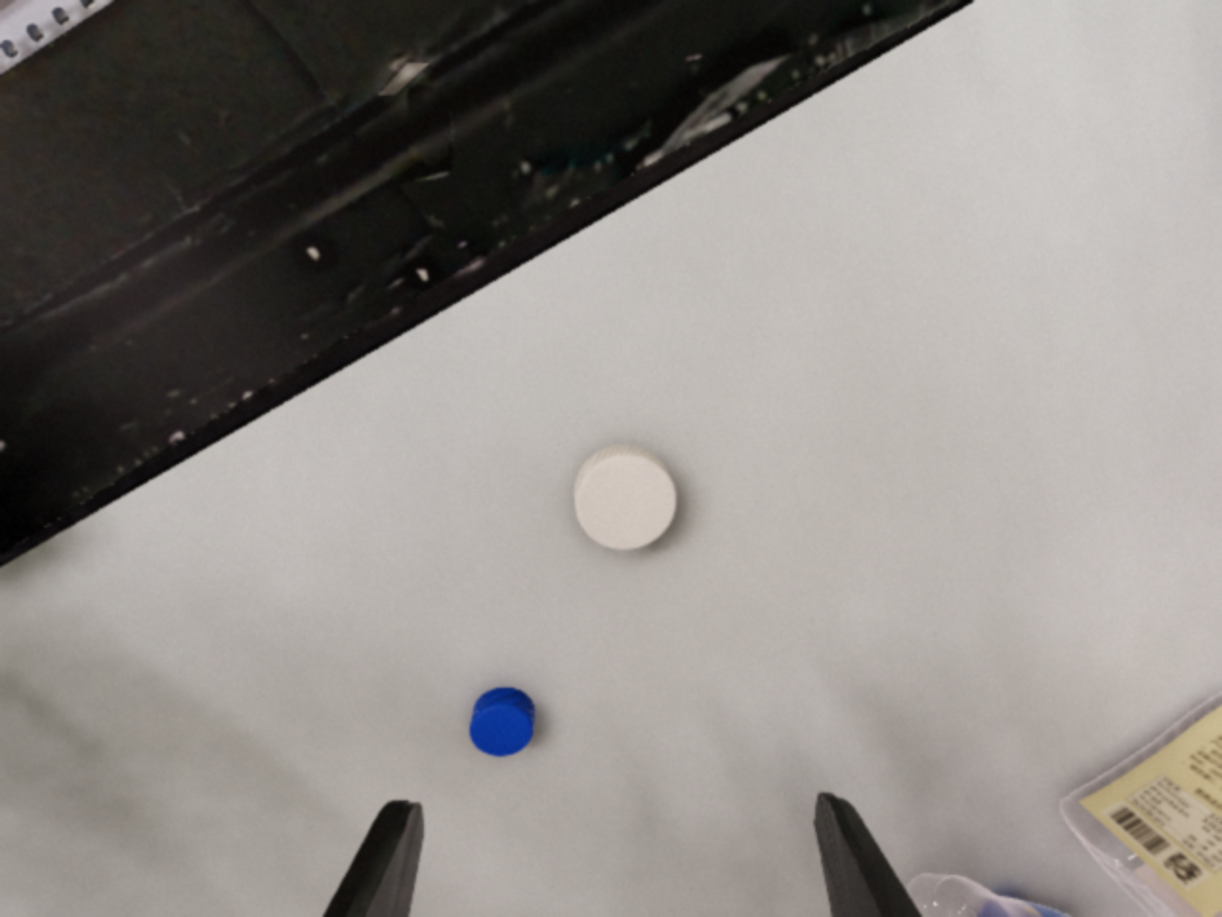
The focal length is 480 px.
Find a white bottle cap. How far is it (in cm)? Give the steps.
Position in the image: (611, 501)
Endpoints: (625, 445), (625, 549)
Apparent size = 549 - 445 = 104 px
Real size: about 4.4 cm
Distance = focal length * real size / apparent size = 480 * 4.4 / 104 = 20.3 cm
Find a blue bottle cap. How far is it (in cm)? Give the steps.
Position in the image: (499, 719)
Endpoints: (502, 687), (502, 756)
Apparent size = 756 - 687 = 69 px
Real size: about 3.2 cm
Distance = focal length * real size / apparent size = 480 * 3.2 / 69 = 22.3 cm
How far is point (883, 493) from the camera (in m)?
0.226
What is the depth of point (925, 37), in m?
0.177
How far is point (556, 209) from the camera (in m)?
0.180
